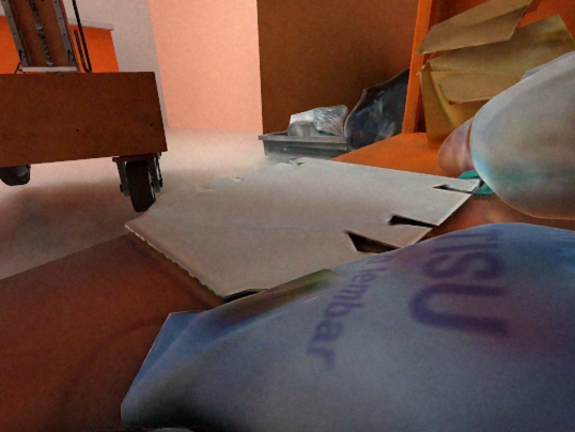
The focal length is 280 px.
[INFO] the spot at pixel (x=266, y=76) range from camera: 162 centimetres
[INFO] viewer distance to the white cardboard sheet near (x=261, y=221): 27 centimetres
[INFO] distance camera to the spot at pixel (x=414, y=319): 8 centimetres
